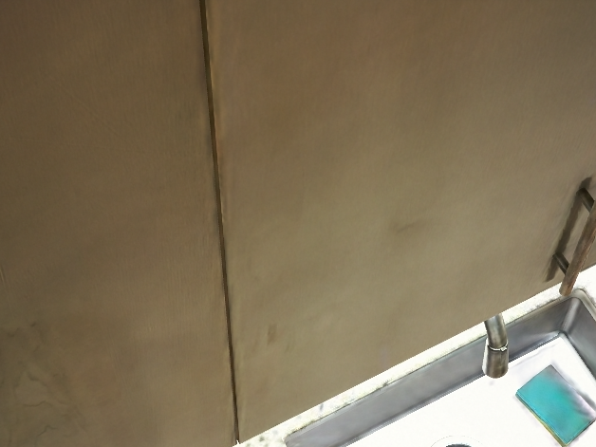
Find the distance between the sponge seen at [553, 405] and point [474, 291]. Use a full sentence.
Answer: The straight-line distance between the sponge seen at [553, 405] and point [474, 291] is 33.7 in.
quick q: the sponge seen at [553, 405] under 100 in from the cam? Write 1 for yes and 0 for no.
Answer: 1
quick q: point [305, 265] under 30 in from the cam? Write 1 for yes and 0 for no.
Answer: 0
What depth does the camera see point [474, 291] at? Tell me briefly.
Answer: In camera coordinates, point [474, 291] has a depth of 53.8 in.
how far point [565, 152] from point [458, 213]
Use a full sentence.
Answer: Measured point to point, point [565, 152] and point [458, 213] are 4.2 in apart.
What's the camera-distance offset of point [565, 152] beyond point [76, 304]? Use a full sentence.
Answer: The difference in camera distance, point [565, 152] minus point [76, 304], is 8.4 in.
